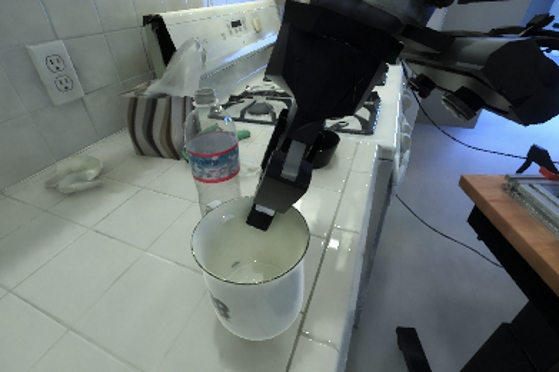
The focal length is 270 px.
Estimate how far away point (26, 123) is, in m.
0.51
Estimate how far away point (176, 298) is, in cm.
30.3
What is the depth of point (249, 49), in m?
0.96
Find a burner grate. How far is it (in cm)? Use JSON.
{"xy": [370, 126], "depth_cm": 63.6}
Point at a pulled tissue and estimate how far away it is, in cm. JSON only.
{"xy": [186, 56], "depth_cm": 48.5}
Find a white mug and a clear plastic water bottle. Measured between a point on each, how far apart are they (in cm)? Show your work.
White mug: at (249, 269), depth: about 27.1 cm
Clear plastic water bottle: at (206, 140), depth: about 29.1 cm
Gap in the image plane: about 14.2 cm
Depth gap = 29.1 - 27.1 = 2.0 cm
Straight-line distance = sqrt(gap in the image plane^2 + depth gap^2) = sqrt(14.2^2 + 2.0^2) = 14.3 cm
